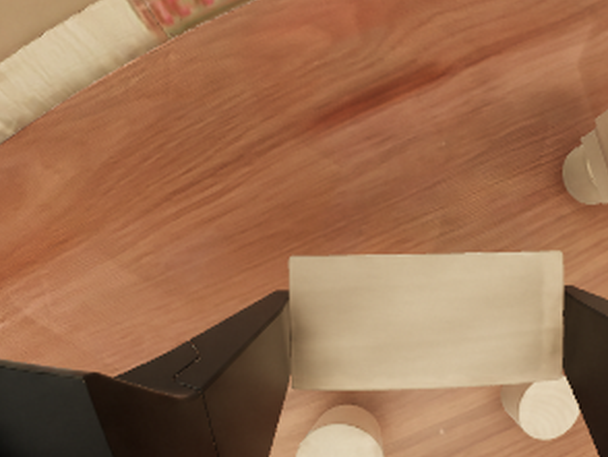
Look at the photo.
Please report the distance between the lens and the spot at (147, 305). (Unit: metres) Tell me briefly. Somewhere near 0.230 m.
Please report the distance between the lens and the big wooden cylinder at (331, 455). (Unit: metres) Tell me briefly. Somewhere near 0.154 m.
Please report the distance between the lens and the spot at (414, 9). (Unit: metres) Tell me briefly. Somewhere near 0.222 m.
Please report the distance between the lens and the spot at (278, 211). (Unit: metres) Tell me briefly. Somewhere near 0.224 m.
